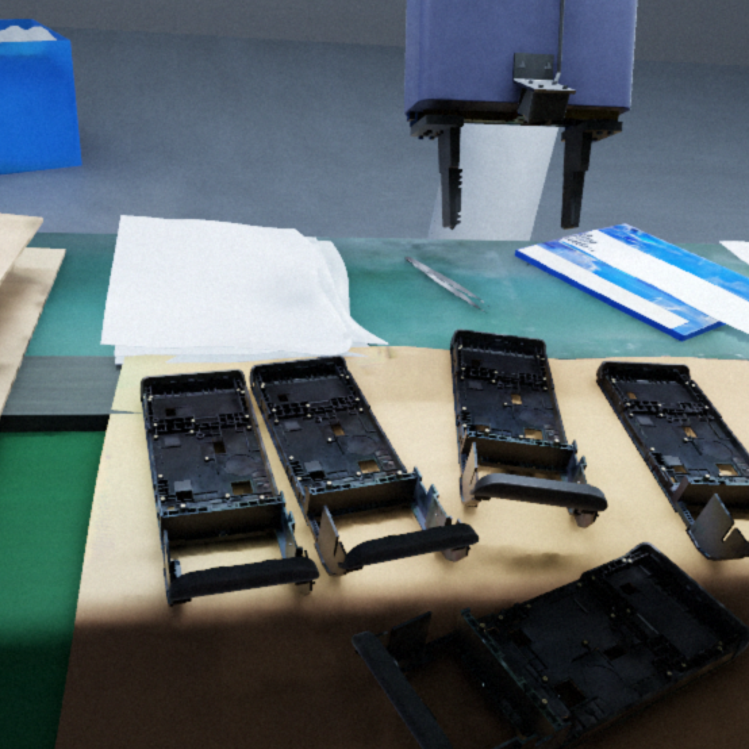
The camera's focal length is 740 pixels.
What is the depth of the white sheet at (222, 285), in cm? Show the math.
Actual span ≈ 18.7 cm
Edge pixels: (109, 280), (322, 291)
Apparent span = √((322 − 109)² + (291 − 280)²) = 213 px
Distance from the camera = focal length × actual span ÷ apparent span = 740 × 18.7 ÷ 213 = 65.0 cm
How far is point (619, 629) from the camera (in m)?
0.408
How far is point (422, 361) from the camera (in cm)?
60.7
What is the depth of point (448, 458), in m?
0.520
